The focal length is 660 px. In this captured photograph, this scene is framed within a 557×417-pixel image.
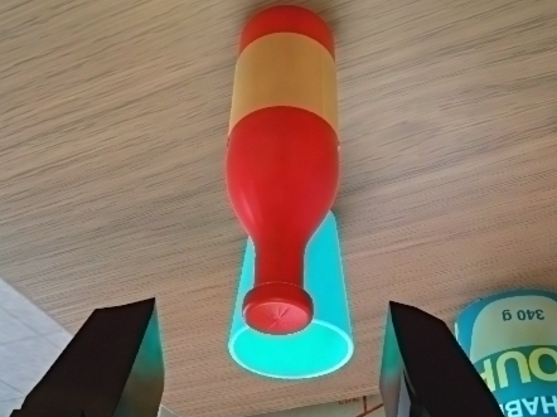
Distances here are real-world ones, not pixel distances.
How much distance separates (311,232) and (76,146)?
0.437 feet

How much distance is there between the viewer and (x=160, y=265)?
1.072ft

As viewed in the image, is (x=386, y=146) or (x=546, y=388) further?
(x=546, y=388)

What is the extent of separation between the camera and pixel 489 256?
12.34 inches

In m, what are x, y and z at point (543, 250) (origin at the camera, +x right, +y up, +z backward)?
(0.125, -0.020, -0.309)

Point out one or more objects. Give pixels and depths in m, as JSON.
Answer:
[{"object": "red ketchup bottle", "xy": [267, 160], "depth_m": 0.171}]

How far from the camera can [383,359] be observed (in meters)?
0.149

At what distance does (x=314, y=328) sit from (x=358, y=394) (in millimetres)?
171

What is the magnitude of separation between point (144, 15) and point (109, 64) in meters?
0.025

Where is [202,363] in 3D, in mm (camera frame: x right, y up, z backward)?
(-47, -95, -405)

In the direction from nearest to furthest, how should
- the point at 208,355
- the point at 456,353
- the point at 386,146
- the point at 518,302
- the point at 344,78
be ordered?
1. the point at 456,353
2. the point at 344,78
3. the point at 386,146
4. the point at 518,302
5. the point at 208,355

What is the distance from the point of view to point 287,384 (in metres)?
0.425

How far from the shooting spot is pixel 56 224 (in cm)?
30.5

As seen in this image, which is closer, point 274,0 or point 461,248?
point 274,0

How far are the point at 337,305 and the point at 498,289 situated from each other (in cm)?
12.3

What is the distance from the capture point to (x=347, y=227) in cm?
30.0

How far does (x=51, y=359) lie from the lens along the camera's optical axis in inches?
75.09

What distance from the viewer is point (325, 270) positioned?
25.9 centimetres
